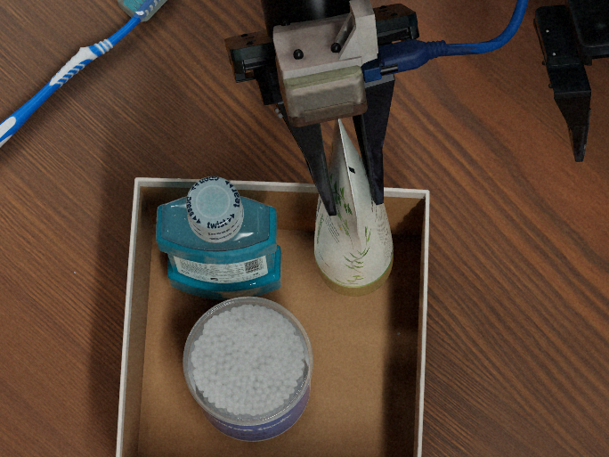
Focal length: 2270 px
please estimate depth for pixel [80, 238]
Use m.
1.51 meters
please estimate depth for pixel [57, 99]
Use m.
1.54 meters
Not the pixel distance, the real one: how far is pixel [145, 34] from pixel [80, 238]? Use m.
0.15 meters
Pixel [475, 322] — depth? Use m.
1.49 meters
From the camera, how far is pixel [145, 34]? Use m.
1.55 meters
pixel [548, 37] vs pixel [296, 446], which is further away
pixel [296, 446]
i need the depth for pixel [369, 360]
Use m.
1.48 meters
